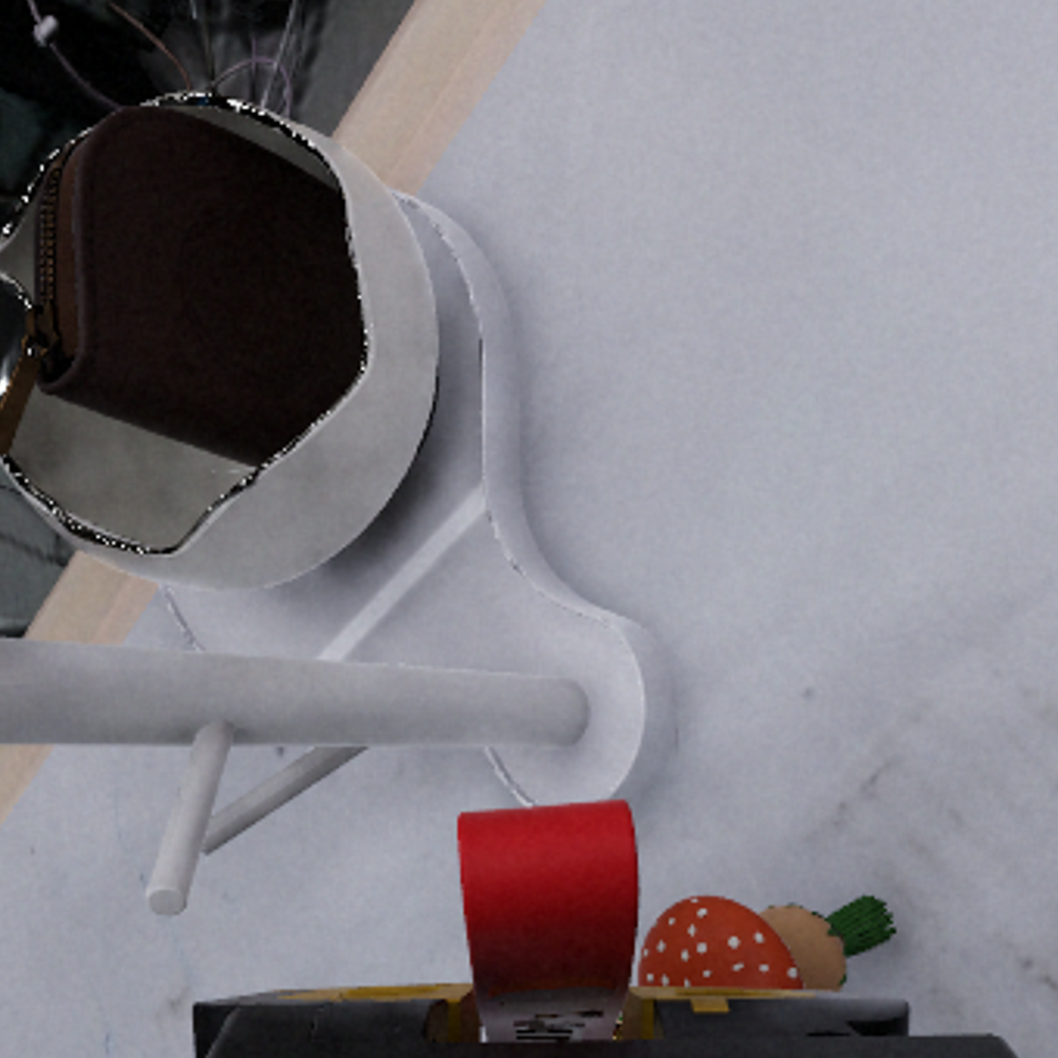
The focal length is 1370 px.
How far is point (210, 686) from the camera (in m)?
0.277
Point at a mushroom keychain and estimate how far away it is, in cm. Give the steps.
Location: (527, 987)
Edges: (467, 929), (637, 917)
Apparent size = √((637 - 467)² + (929 - 917)²) = 170 px
Real size ≈ 1.6 cm
Depth = focal length · real size / apparent size = 1370 · 1.6 / 170 = 12.9 cm
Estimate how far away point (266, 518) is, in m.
0.361
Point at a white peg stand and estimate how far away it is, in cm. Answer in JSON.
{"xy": [574, 698], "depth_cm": 36.9}
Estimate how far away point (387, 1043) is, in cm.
11.8
